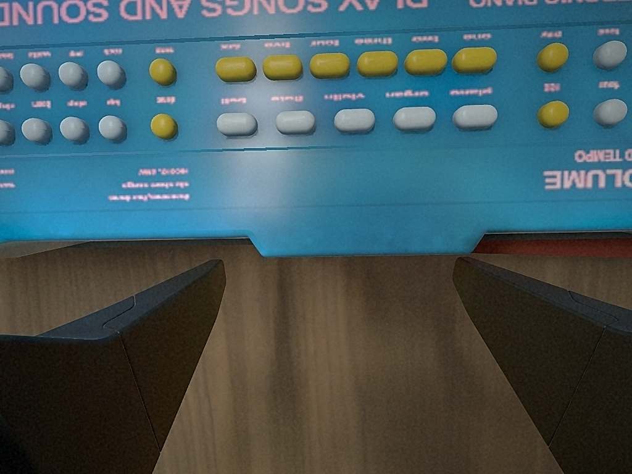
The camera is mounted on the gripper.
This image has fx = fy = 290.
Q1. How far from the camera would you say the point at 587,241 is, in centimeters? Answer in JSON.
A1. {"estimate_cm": 12.6}

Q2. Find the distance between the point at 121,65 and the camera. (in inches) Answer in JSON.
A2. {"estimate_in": 3.2}

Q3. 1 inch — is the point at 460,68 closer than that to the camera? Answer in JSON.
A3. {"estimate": false}

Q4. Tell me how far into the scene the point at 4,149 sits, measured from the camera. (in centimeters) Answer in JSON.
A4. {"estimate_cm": 8.3}

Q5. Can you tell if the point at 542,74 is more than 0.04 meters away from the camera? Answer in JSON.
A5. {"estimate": true}

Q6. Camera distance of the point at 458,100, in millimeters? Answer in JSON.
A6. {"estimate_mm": 78}

